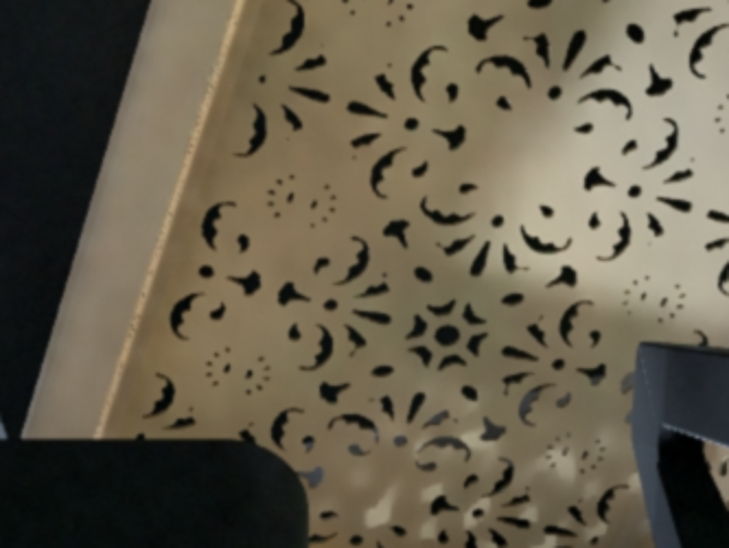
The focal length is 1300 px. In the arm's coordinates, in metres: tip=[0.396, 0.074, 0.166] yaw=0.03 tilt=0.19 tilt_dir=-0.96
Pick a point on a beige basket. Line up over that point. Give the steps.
Beige basket: at (106, 380)
Spot straight below the gripper: (264, 57)
Offset right in the image ≈ -0.038 m
Offset up in the image ≈ -0.055 m
Image right, in the arm's axes = (cos(yaw), sin(yaw)) = (cos(0.03), sin(0.03)) = (1.000, 0.030)
Image up, in the arm's axes = (-sin(yaw), cos(yaw)) = (-0.030, 1.000)
Move = offset right · image right + offset up · image up = -0.038 · (1.000, 0.030) + (-0.055) · (-0.030, 1.000) = (-0.036, -0.056) m
New position = tip + move = (0.396, 0.074) + (-0.036, -0.056) = (0.360, 0.018) m
Distance to move = √((-0.036)² + (-0.056)²) = 0.067 m
Lined up to begin with (within 0.02 m)? 0.067 ≥ 0.02, so no
